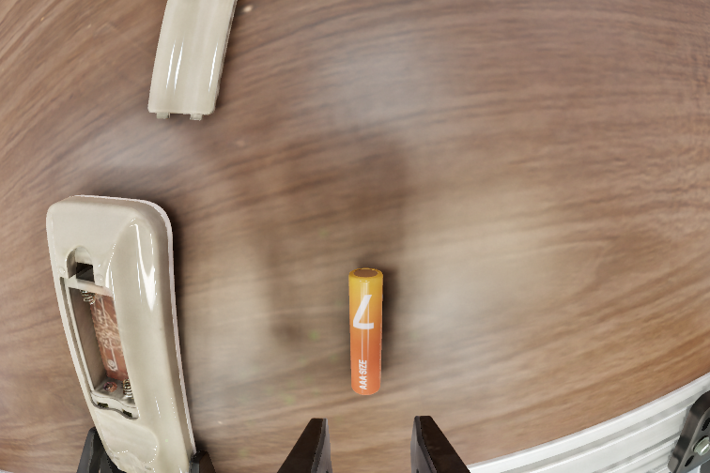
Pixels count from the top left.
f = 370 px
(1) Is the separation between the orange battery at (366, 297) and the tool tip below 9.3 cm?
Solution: Yes.
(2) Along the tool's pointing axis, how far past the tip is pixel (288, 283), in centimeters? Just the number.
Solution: 3.8
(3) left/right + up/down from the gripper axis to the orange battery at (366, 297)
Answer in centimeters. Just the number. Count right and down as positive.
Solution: [-0.1, -2.9]
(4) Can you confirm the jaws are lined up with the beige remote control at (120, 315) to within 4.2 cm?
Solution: No.
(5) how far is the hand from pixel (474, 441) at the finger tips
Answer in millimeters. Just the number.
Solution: 72
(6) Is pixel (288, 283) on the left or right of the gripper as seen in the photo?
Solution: left
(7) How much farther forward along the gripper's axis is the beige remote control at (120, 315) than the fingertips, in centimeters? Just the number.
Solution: 1.5
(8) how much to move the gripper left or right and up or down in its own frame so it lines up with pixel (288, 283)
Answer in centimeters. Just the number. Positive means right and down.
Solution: [-2.6, -2.8]
